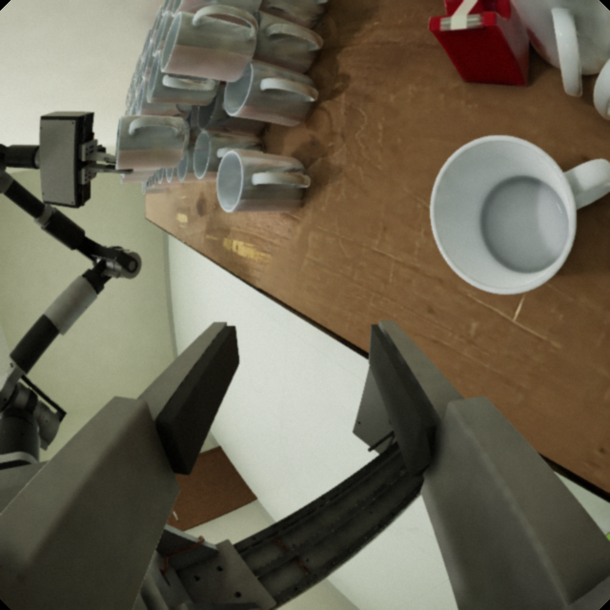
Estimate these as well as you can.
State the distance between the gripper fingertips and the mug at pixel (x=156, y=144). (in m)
around 0.390 metres
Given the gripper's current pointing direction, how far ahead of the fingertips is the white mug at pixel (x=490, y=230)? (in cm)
around 13.2 centimetres
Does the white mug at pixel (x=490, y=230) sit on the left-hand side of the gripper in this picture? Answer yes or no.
no
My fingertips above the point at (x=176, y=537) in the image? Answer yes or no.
yes
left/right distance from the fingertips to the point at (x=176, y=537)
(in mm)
left 163 millimetres
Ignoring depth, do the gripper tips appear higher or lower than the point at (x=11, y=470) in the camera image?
higher
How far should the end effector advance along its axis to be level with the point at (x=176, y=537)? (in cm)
around 8.8 centimetres
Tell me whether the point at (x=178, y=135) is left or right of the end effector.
left
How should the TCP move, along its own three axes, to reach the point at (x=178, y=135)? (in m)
left 0.182 metres, up 0.166 metres, forward 0.311 metres
